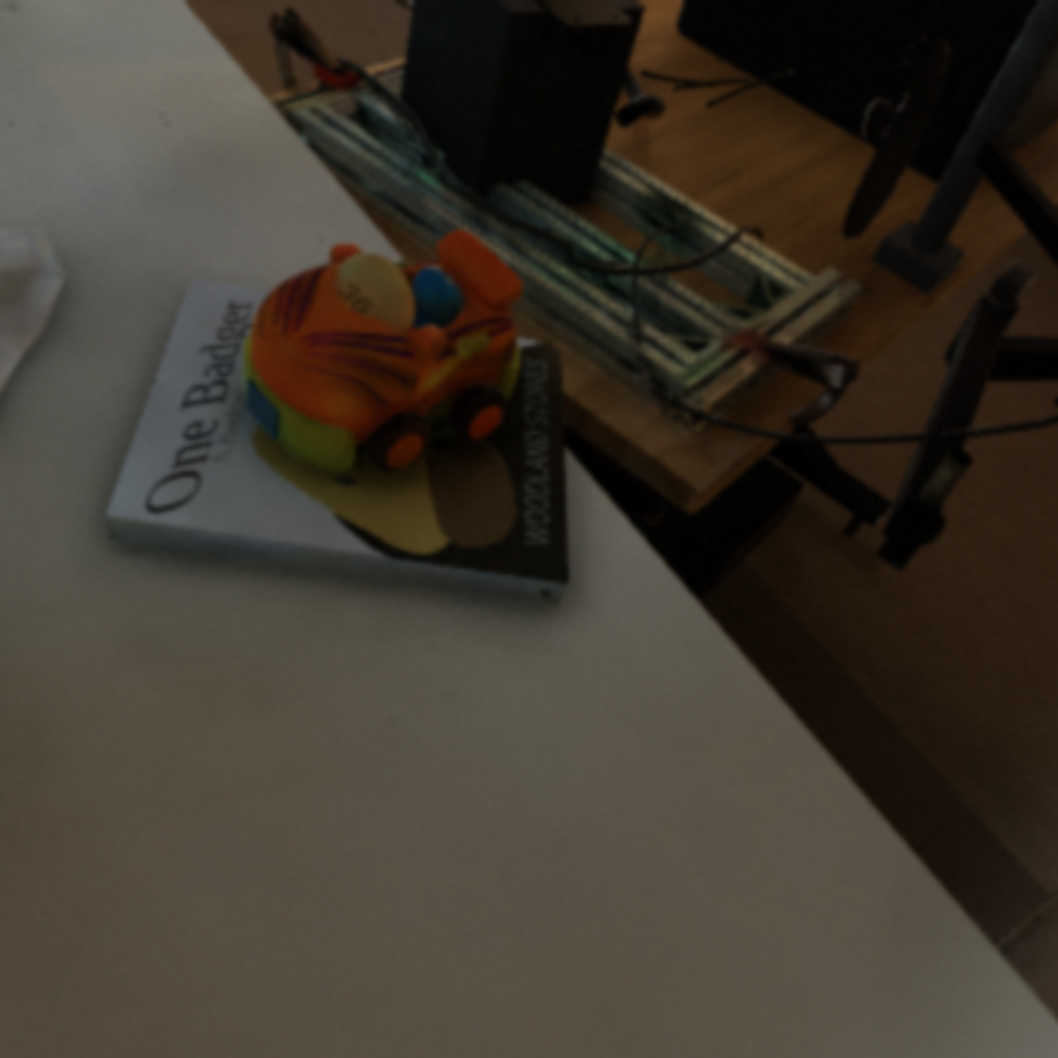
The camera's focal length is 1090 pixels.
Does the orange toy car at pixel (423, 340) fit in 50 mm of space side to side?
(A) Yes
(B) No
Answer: (B) No
